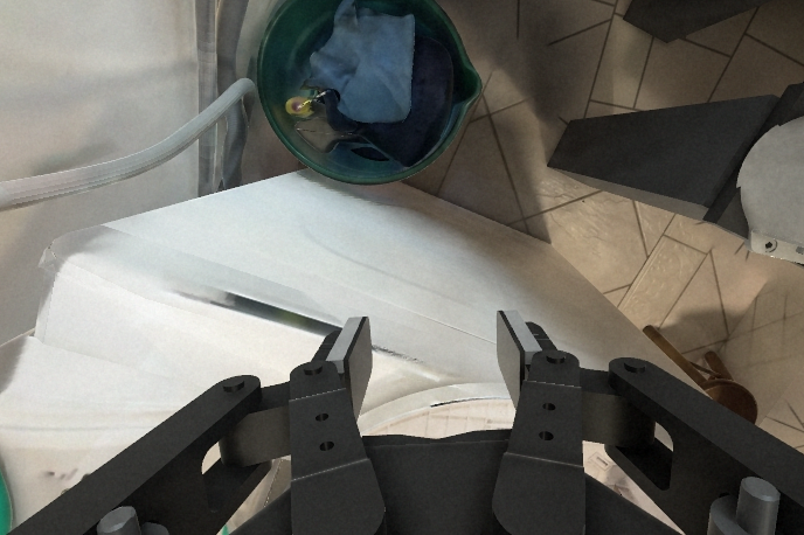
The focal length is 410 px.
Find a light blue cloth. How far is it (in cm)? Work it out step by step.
Position in the image: (361, 77)
Edges: (347, 116), (387, 14)
Apparent size = sqrt((387 - 347)**2 + (116 - 14)**2) = 110 px
True size ~ 18.4 cm
Depth = focal length * true size / apparent size = 410 * 18.4 / 110 = 68.6 cm
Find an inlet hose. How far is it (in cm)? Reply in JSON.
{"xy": [78, 181], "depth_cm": 29.8}
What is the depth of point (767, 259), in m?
1.277
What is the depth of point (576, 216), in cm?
124.0
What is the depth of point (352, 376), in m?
0.120
